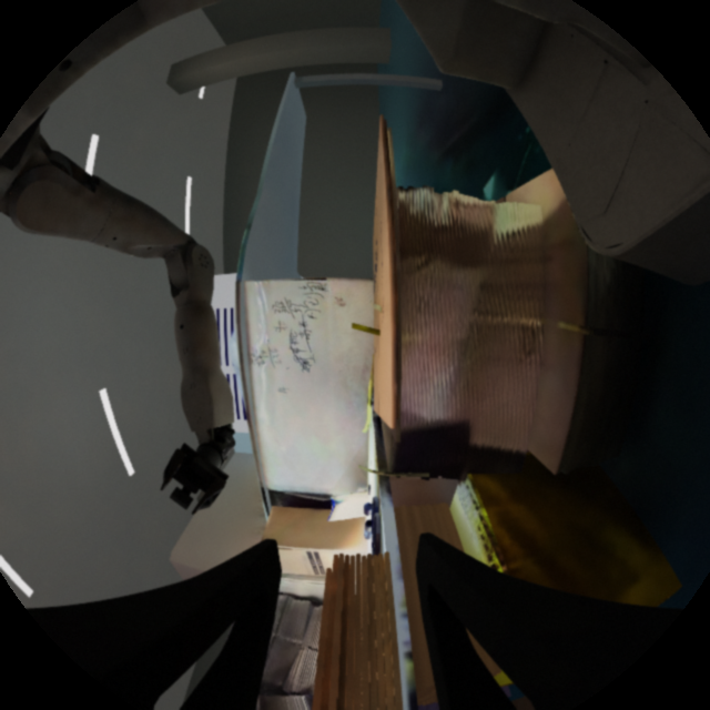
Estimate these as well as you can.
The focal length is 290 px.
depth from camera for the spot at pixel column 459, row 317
38 centimeters.
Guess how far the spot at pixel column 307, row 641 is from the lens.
62 centimeters.
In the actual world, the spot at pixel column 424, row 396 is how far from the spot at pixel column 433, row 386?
2 centimeters.
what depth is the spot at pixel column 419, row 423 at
41 centimeters.
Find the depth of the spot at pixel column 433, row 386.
40 centimeters.
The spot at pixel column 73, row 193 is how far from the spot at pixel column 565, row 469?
85 centimeters.
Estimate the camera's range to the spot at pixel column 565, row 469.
32 centimeters.
